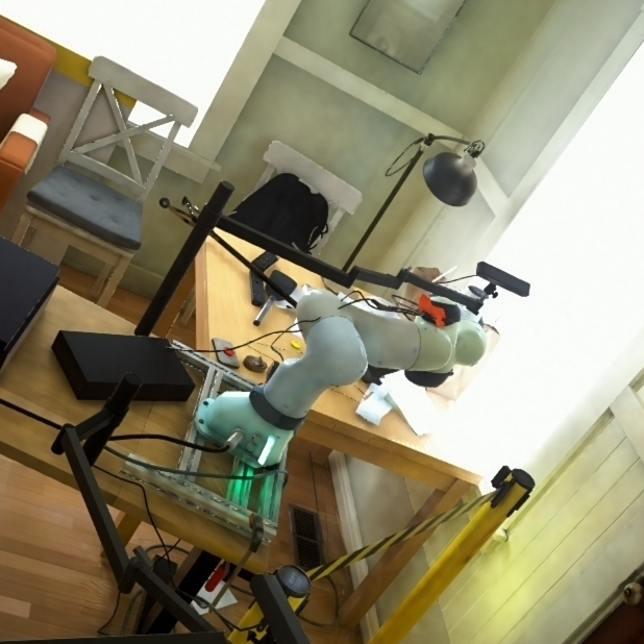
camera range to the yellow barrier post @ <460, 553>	232 cm.
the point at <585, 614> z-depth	222 cm.
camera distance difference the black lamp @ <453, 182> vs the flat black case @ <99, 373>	116 cm.
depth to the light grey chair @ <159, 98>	355 cm.
